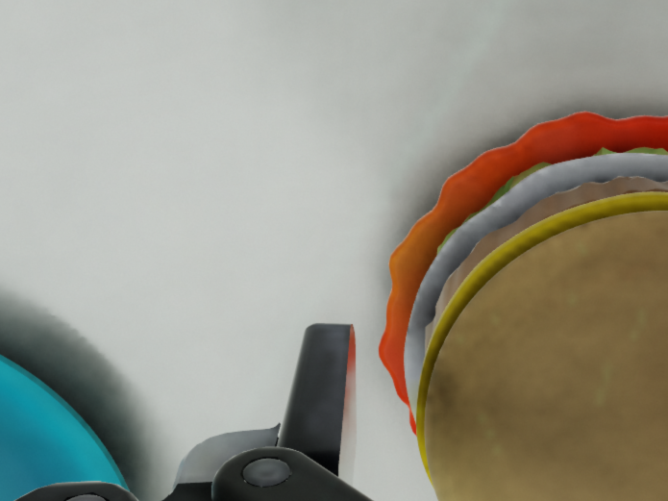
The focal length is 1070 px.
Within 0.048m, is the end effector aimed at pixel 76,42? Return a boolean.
False
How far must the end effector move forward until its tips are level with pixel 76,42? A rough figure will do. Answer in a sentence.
Counting only the direction the gripper points, pixel 76,42 is ahead of the jaw tips by 3cm.
